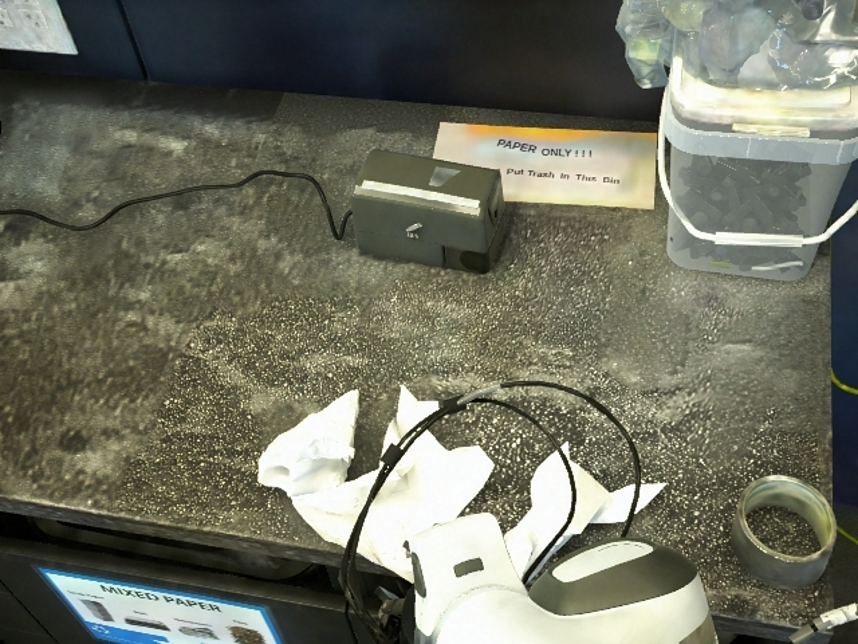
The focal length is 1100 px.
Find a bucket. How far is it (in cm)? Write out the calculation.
Location: (736, 227)
Edge pixels: (658, 166), (840, 188)
Size in pixels = sqrt((840 - 658)**2 + (188 - 166)**2) = 183 px
Physical size ~ 18.0 cm
Distance from the camera = focal length * physical size / size in pixels = 1100 * 18.0 / 183 = 108.2 cm
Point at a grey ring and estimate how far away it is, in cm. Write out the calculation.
Location: (788, 577)
Edge pixels: (769, 586), (798, 479)
Size in pixels = sqrt((798 - 769)**2 + (586 - 479)**2) = 111 px
Physical size ~ 9.8 cm
Distance from the camera = focal length * physical size / size in pixels = 1100 * 9.8 / 111 = 97.1 cm
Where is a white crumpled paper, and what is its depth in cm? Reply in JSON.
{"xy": [319, 458], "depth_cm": 103.7}
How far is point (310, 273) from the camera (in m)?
1.25
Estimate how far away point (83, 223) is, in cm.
132.9
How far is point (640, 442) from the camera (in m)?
1.08
